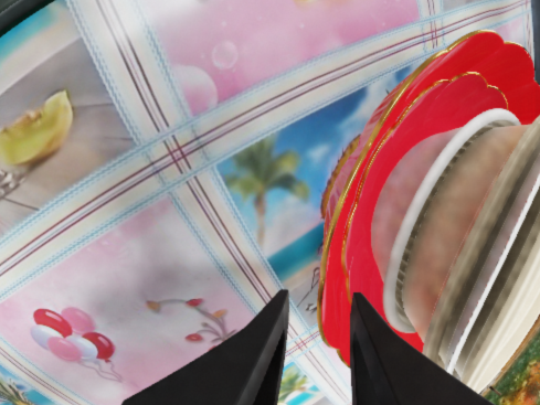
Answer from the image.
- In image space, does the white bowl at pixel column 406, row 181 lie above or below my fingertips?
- Above.
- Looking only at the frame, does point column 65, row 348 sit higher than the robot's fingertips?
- No.
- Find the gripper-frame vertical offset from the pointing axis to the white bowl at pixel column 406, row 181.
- Up: 32 millimetres.
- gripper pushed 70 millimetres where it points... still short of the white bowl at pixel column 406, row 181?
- No.
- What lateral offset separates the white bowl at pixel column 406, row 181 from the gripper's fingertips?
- Right: 38 millimetres.
